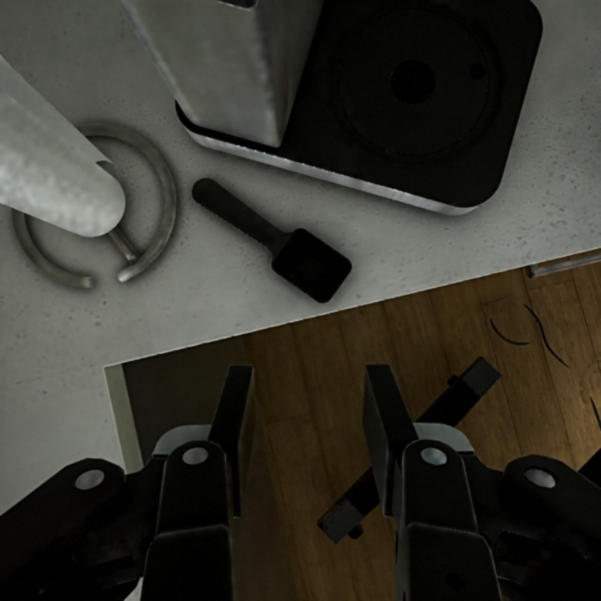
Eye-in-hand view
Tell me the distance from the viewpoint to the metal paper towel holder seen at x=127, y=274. approximately 0.367 m
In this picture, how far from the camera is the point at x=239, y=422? approximately 0.102 m
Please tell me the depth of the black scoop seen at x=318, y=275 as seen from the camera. approximately 0.367 m
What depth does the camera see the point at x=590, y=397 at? approximately 1.252 m
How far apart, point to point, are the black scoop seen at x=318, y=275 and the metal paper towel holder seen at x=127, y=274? approximately 0.159 m
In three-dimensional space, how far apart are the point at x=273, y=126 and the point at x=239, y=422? approximately 0.249 m
